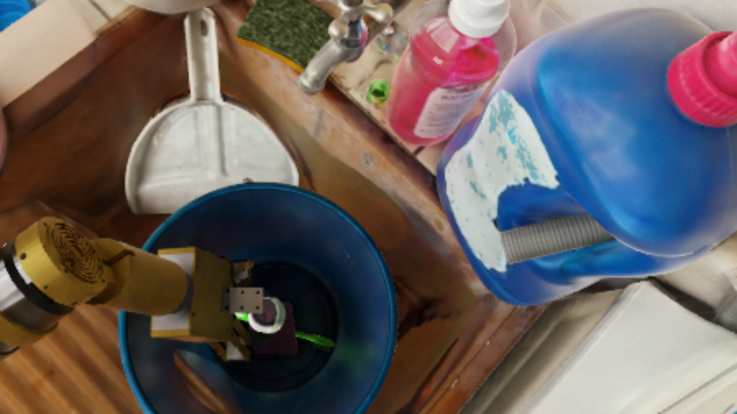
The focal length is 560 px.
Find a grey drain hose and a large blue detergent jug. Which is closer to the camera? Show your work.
Grey drain hose: pixel (560, 234), depth ≈ 42.5 cm
Large blue detergent jug: pixel (542, 138), depth ≈ 37.5 cm
Compare the depths: 37.5 < 42.5
Closer to the camera: large blue detergent jug
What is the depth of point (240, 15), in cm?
65.0
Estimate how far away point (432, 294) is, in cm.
81.5
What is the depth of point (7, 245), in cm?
36.8
